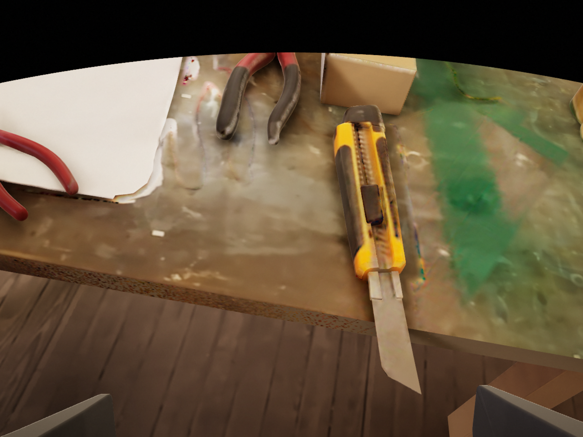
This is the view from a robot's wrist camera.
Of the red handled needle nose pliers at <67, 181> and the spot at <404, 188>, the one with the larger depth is the spot at <404, 188>.
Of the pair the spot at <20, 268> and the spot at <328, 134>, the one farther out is the spot at <328, 134>.
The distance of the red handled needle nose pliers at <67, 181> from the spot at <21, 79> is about 12.5 centimetres.
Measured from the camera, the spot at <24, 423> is 93.6 centimetres away.
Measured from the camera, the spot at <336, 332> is 113.5 centimetres away.
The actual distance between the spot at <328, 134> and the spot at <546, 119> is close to 20.8 centimetres.
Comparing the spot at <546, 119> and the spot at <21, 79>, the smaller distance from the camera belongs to the spot at <21, 79>.
